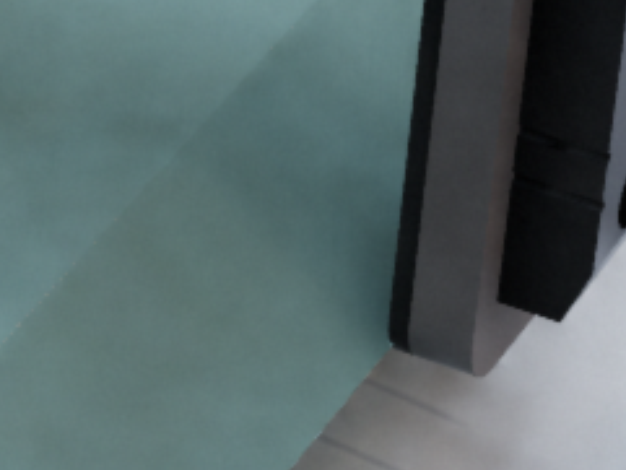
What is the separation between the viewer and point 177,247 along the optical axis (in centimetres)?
47.8

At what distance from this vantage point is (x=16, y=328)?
465mm

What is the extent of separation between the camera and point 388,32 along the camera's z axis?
1.656 ft

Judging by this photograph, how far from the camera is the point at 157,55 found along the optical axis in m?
0.495

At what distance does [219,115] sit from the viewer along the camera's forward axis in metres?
0.489

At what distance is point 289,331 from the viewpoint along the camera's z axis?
18.84 inches

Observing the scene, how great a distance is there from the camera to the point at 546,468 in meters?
0.500

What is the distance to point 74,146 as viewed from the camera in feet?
1.589

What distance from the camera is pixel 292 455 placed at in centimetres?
47.1
